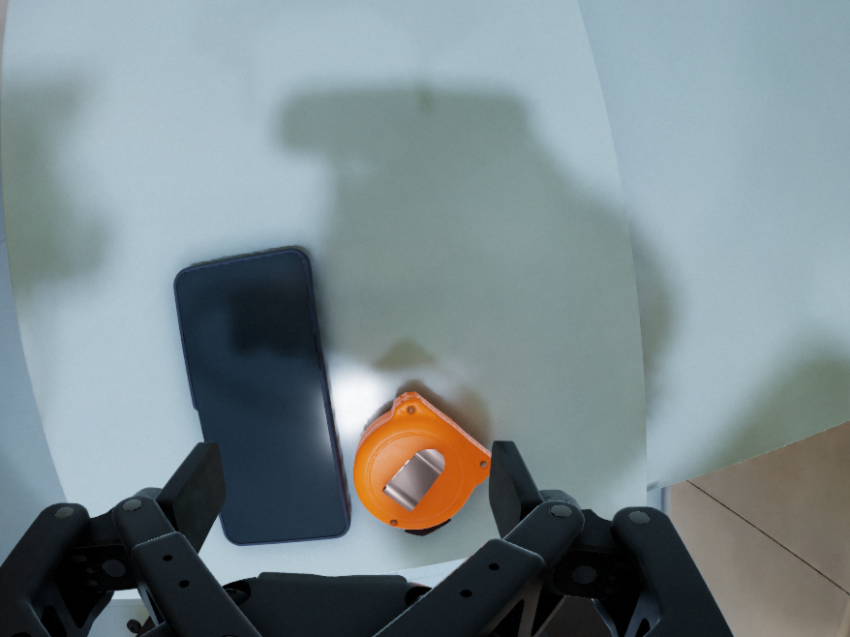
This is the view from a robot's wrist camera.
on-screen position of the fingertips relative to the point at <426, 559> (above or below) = above
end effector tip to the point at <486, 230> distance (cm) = 16.1
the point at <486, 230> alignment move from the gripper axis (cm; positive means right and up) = 6.5, 6.8
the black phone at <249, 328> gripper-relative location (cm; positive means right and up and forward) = -6.6, 1.9, 10.8
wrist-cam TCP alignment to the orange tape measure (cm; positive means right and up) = 2.0, -4.8
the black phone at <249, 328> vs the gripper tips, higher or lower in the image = higher
